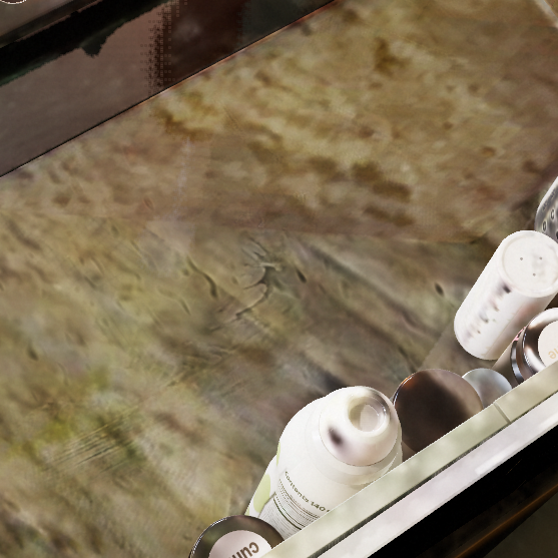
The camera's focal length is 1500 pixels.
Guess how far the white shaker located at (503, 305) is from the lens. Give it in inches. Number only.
30.5

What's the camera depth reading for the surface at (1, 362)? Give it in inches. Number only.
31.4

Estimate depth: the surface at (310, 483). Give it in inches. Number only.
24.7

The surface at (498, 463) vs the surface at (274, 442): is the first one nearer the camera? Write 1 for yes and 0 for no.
1

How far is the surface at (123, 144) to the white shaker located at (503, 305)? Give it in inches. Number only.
9.4

